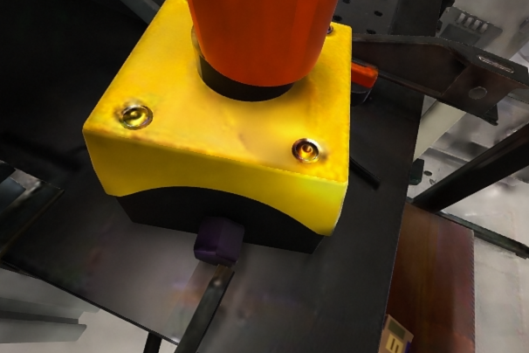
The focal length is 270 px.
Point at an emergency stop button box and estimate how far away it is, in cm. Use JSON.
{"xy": [243, 103], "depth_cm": 7.7}
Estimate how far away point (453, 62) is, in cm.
13.6
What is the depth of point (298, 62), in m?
0.065
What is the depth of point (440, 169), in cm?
105.5
